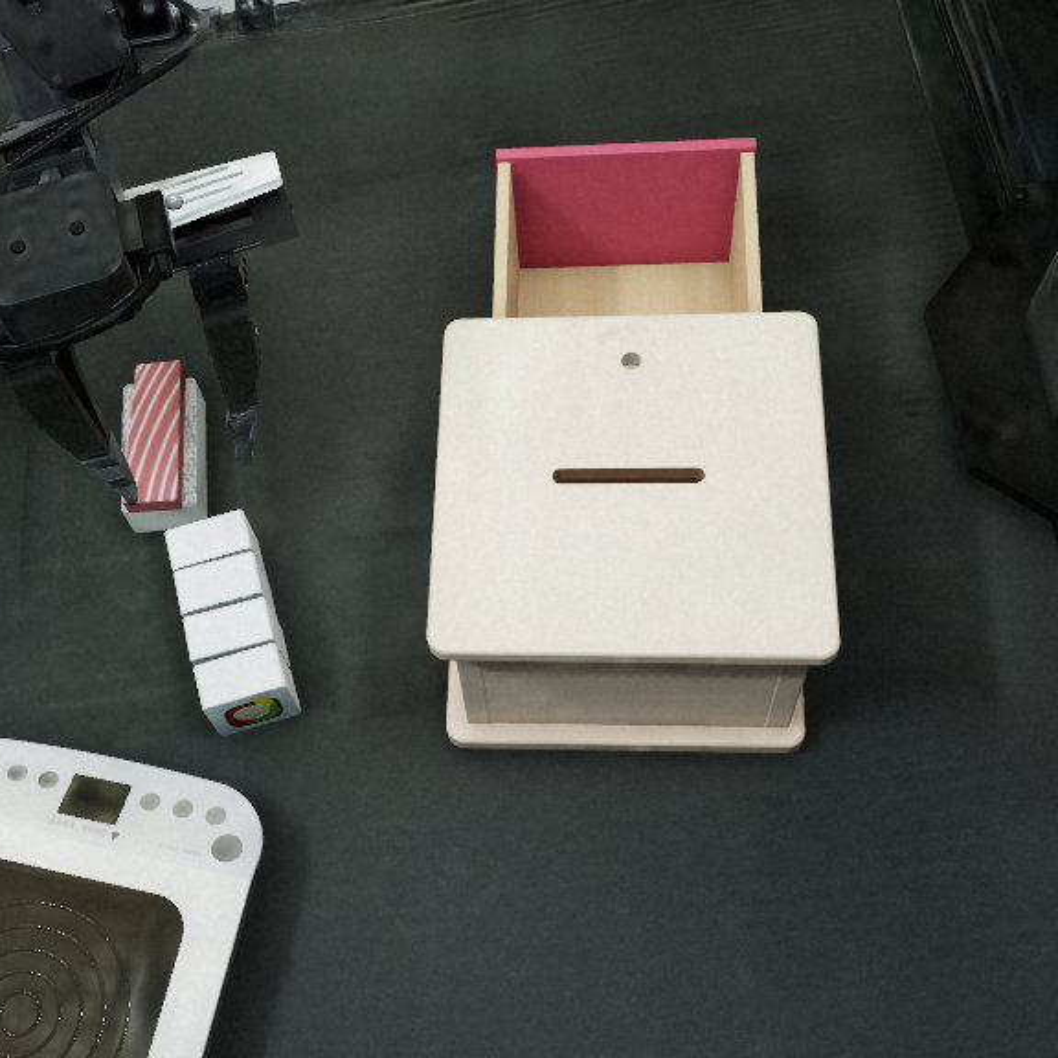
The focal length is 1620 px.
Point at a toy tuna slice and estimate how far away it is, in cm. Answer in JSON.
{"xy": [153, 432], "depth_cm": 75.6}
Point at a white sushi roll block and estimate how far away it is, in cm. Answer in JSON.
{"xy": [221, 529], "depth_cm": 72.3}
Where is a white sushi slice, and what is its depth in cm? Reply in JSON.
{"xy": [263, 625], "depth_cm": 69.9}
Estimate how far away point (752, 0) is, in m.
0.86
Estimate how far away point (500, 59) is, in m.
0.87
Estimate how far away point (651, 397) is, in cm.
64.0
